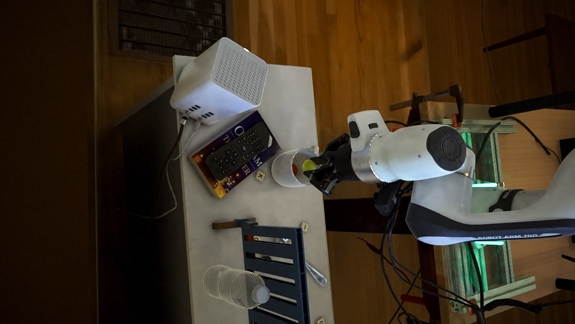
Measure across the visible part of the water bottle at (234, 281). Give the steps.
Actual size ≈ 6.3 cm
Opposite edges: (229, 303), (237, 269)
Size in pixels = √((237 - 229)² + (303 - 269)²) = 35 px
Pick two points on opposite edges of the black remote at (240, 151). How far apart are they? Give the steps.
Actual size ≈ 5.5 cm
Opposite edges: (232, 140), (247, 161)
Size in pixels = √((247 - 232)² + (161 - 140)²) = 26 px
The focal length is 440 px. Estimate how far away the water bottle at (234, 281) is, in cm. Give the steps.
Distance from the camera = focal length · actual size / size in pixels = 440 · 6.3 / 35 = 79.2 cm
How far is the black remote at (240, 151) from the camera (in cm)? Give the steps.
Distance from the camera = focal length · actual size / size in pixels = 440 · 5.5 / 26 = 93.1 cm
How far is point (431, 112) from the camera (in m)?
1.201
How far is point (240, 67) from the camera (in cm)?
77.8
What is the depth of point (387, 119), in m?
2.143
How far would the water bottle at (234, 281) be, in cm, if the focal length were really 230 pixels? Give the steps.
Distance from the camera = focal length · actual size / size in pixels = 230 · 6.3 / 35 = 41.4 cm
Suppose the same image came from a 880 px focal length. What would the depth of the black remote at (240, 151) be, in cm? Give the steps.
Distance from the camera = focal length · actual size / size in pixels = 880 · 5.5 / 26 = 186.2 cm
